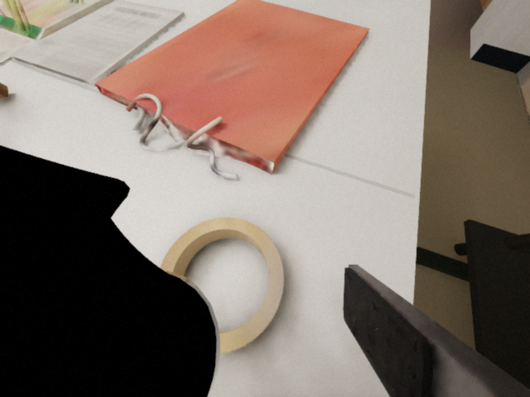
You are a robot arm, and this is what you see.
Is the gripper going to be short of the orange paper bag at (x=273, y=78) even after moving 6 inches in the direction it points?
Answer:
yes
Is the gripper going to be short of the point at (x=344, y=165) even after moving 4 inches in the direction it points?
Answer:
yes
Is the gripper going to be short of the point at (x=357, y=385) even after moving 4 inches in the direction it points?
Answer:
no
Is the gripper going to be short of the point at (x=228, y=81) even after moving 5 inches in the direction it points?
Answer:
yes
What's the lateral misalignment of the point at (x=228, y=81) relative to the jaws?
Answer:
To line the gripper up with the point at (x=228, y=81), it needs to move 1.7 inches left.
To aim at the orange paper bag at (x=273, y=78), where should the TCP go, across and up or down?
Answer:
For the TCP to aim directly at the orange paper bag at (x=273, y=78), the required in-plane correction is 0.9 inches right and 8.2 inches up.
In this picture, the point at (x=357, y=385) is left of the gripper or right?
Answer:
With the gripper as reference, the point at (x=357, y=385) sits to the right.
What left-right and up-down translation of the end effector aligns it with the point at (x=344, y=165), leaving depth alone?
Answer:
For a straight-on approach to the point at (x=344, y=165), shift the end effector 4.1 inches right and 2.9 inches up.
